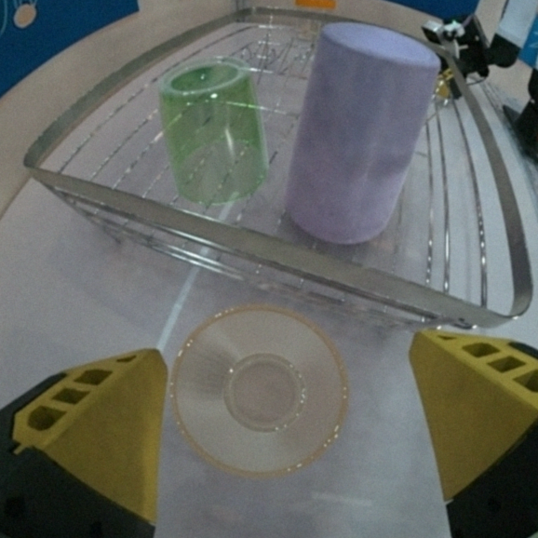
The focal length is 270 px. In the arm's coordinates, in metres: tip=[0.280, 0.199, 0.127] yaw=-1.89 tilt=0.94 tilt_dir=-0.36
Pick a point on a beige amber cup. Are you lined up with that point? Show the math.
Beige amber cup: pixel (269, 411)
Spot straight below the gripper: (282, 372)
Offset right in the image ≈ -0.009 m
Offset up in the image ≈ -0.026 m
Image right, in the arm's axes = (cos(yaw), sin(yaw)) = (cos(-1.89), sin(-1.89)) = (-0.314, -0.949)
Image up, in the arm's axes = (-sin(yaw), cos(yaw)) = (0.949, -0.314)
Move = offset right · image right + offset up · image up = -0.009 · (-0.314, -0.949) + (-0.026) · (0.949, -0.314) = (-0.022, 0.017) m
Goal = tip + move = (0.280, 0.199) + (-0.022, 0.017) = (0.258, 0.216) m
Distance to move = √((-0.022)² + 0.017²) = 0.028 m
Lined up (within 0.02 m)? 0.028 ≥ 0.02, so no
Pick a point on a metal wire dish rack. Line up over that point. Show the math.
Metal wire dish rack: pixel (331, 264)
Spot straight below the gripper: (282, 372)
Offset right in the image ≈ 0.016 m
Offset up in the image ≈ 0.025 m
Image right, in the arm's axes = (cos(yaw), sin(yaw)) = (cos(-1.89), sin(-1.89)) = (-0.314, -0.949)
Image up, in the arm's axes = (-sin(yaw), cos(yaw)) = (0.949, -0.314)
Move = offset right · image right + offset up · image up = 0.016 · (-0.314, -0.949) + 0.025 · (0.949, -0.314) = (0.019, -0.023) m
Goal = tip + move = (0.280, 0.199) + (0.019, -0.023) = (0.299, 0.176) m
Distance to move = √(0.019² + (-0.023)²) = 0.030 m
Lined up already (within 0.02 m)? 0.030 ≥ 0.02, so no
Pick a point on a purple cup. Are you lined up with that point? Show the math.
Purple cup: pixel (383, 68)
Spot straight below the gripper: (282, 372)
Offset right in the image ≈ 0.042 m
Offset up in the image ≈ 0.093 m
Image right, in the arm's axes = (cos(yaw), sin(yaw)) = (cos(-1.89), sin(-1.89)) = (-0.314, -0.949)
Image up, in the arm's axes = (-sin(yaw), cos(yaw)) = (0.949, -0.314)
Move = offset right · image right + offset up · image up = 0.042 · (-0.314, -0.949) + 0.093 · (0.949, -0.314) = (0.075, -0.069) m
Goal = tip + move = (0.280, 0.199) + (0.075, -0.069) = (0.355, 0.130) m
Distance to move = √(0.075² + (-0.069)²) = 0.102 m
Lined up (within 0.02 m)? 0.102 ≥ 0.02, so no
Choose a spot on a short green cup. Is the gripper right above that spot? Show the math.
Short green cup: pixel (218, 114)
Spot straight below the gripper: (282, 372)
Offset right in the image ≈ -0.034 m
Offset up in the image ≈ 0.130 m
Image right, in the arm's axes = (cos(yaw), sin(yaw)) = (cos(-1.89), sin(-1.89)) = (-0.314, -0.949)
Image up, in the arm's axes = (-sin(yaw), cos(yaw)) = (0.949, -0.314)
Move = offset right · image right + offset up · image up = -0.034 · (-0.314, -0.949) + 0.130 · (0.949, -0.314) = (0.134, -0.009) m
Goal = tip + move = (0.280, 0.199) + (0.134, -0.009) = (0.414, 0.190) m
Distance to move = √(0.134² + (-0.009)²) = 0.134 m
Lined up (within 0.02 m)? 0.134 ≥ 0.02, so no
